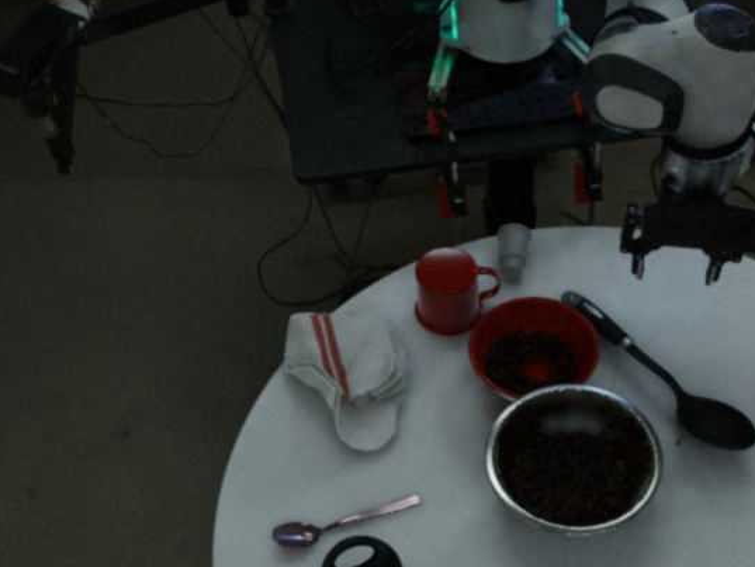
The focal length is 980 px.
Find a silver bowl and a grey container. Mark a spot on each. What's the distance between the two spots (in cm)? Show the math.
Silver bowl: at (572, 398), depth ≈ 115.6 cm
Grey container: at (509, 241), depth ≈ 133.0 cm
Gap across the image ≈ 23.1 cm
Depth gap = 133.0 − 115.6 = 17.4 cm
Straight-line distance = √(gap across the image² + depth gap²) = √(23.1² + 17.4²) = 28.9 cm
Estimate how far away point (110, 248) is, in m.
2.347
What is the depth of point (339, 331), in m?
1.240
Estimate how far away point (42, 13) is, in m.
0.945
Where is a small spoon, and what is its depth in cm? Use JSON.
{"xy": [311, 535], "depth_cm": 112.1}
